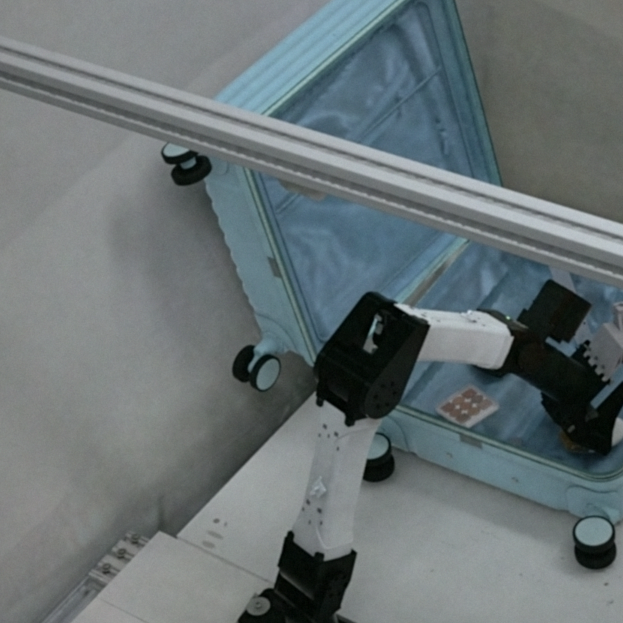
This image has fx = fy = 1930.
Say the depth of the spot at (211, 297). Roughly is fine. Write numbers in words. two hundred sixty-seven centimetres
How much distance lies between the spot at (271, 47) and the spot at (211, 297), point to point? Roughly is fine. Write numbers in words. thirty-six centimetres
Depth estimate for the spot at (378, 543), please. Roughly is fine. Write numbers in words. two hundred fifty-three centimetres
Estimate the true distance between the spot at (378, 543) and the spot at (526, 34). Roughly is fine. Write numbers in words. seventy-four centimetres
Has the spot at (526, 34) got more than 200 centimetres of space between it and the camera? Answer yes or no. yes
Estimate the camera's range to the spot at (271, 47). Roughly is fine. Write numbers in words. two hundred seventy centimetres
